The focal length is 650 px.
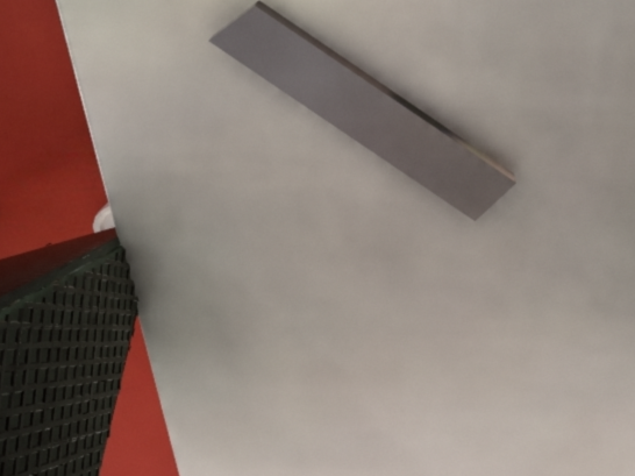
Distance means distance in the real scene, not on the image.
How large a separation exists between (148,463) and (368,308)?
11.3cm

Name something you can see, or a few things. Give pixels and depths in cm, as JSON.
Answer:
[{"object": "off-white rectangular slab", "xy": [309, 322], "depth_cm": 7.8}]

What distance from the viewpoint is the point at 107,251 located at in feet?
0.235

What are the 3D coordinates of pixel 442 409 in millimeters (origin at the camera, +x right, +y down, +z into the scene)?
(16, 21, 84)

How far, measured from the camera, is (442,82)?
5.9 cm

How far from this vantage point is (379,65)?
0.059m

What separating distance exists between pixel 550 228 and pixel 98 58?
48mm

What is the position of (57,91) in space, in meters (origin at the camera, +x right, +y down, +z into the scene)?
(-0.043, -0.025, 0.113)

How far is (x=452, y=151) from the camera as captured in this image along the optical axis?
61 mm

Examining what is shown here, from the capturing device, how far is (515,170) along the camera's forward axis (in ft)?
0.208

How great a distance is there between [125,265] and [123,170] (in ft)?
0.038

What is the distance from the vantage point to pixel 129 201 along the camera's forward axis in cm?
7.1

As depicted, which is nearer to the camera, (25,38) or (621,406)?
(621,406)

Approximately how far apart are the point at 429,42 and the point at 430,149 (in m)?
0.010

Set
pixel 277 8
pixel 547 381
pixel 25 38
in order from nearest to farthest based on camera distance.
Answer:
1. pixel 277 8
2. pixel 547 381
3. pixel 25 38

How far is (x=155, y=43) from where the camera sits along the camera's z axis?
60 millimetres

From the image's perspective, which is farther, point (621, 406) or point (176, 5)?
point (621, 406)

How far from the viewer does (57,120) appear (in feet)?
0.380
